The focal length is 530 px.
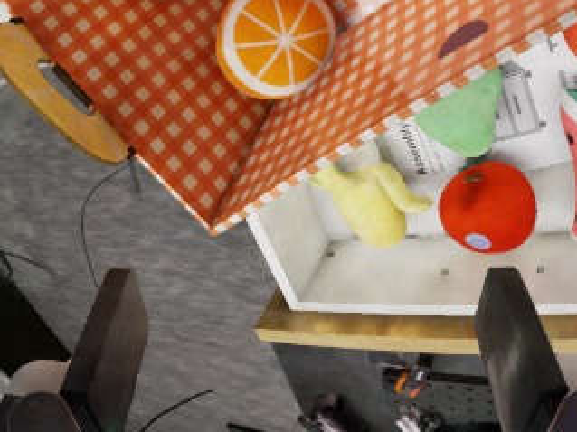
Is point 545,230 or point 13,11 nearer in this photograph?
point 13,11

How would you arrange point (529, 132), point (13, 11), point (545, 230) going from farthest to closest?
point (545, 230) → point (529, 132) → point (13, 11)

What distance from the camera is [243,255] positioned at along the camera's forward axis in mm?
1846

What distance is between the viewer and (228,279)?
6.464 ft

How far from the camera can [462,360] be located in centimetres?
59.0

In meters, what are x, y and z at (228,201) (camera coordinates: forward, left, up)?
(0.237, 0.027, 0.006)

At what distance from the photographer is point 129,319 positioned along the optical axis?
11.3 cm

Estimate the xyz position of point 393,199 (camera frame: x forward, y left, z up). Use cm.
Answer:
(45.4, -9.1, 1.4)

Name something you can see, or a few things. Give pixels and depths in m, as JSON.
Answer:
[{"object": "big red apple plush", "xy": [474, 216], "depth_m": 0.398}]

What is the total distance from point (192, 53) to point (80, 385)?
7.64 inches

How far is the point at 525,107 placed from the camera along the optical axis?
0.40 m

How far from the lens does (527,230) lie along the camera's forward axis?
400 millimetres

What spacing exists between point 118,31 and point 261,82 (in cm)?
7.2

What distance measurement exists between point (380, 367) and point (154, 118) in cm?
52.2

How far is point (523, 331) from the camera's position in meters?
0.10

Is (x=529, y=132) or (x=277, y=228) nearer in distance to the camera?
(x=529, y=132)

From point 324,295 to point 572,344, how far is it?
0.24 m

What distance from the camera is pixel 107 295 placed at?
108 millimetres
